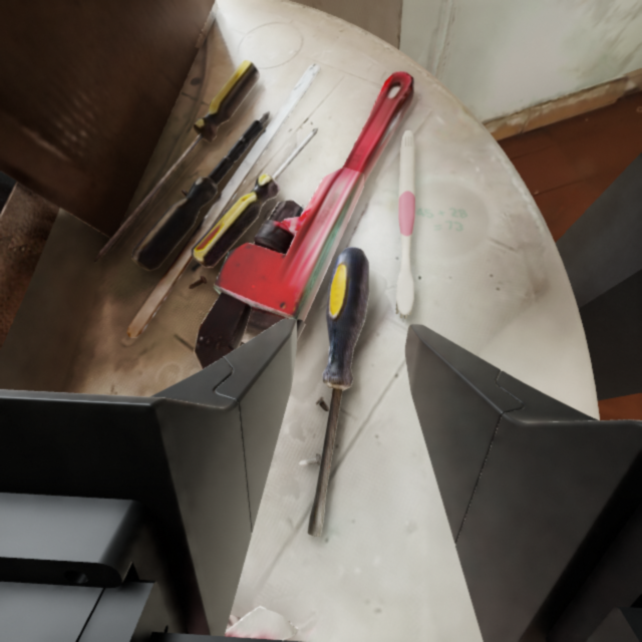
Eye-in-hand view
- Forward distance along the approach axis, fingertips to the black screwdriver at 149,250?
- 15.2 cm
- Forward distance along the approach axis, fingertips to point 226,194?
- 21.0 cm
- Forward distance along the approach axis, fingertips to the white toothbrush at 406,207?
- 17.2 cm
- Forward distance along the approach axis, fingertips to the red pipe wrench at 246,275?
- 12.8 cm
- Forward distance along the approach axis, fingertips to the long screwdriver at 247,79?
- 28.4 cm
